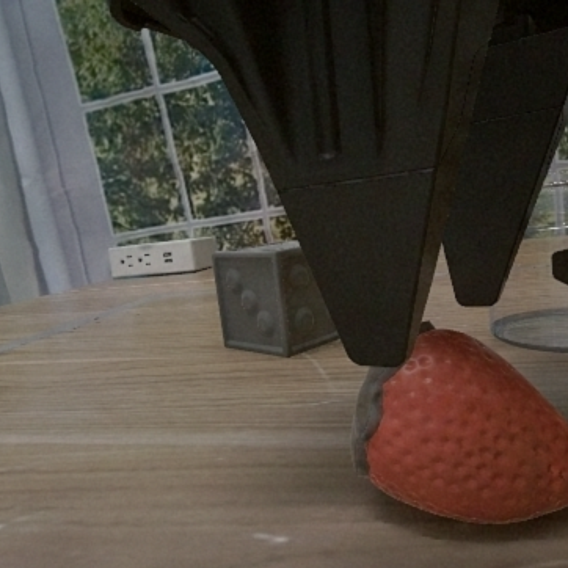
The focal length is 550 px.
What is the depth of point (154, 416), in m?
0.21
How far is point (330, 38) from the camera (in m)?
0.08
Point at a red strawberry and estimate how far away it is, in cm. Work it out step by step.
Location: (452, 435)
Edges: (430, 511), (516, 370)
Size in the image = √((516 − 430)² + (511 − 370)²) = 165 px
Physical size ≈ 3.6 cm
Depth = focal length × physical size / size in the image = 550 × 3.6 / 165 = 12.0 cm
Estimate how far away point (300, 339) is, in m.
0.28
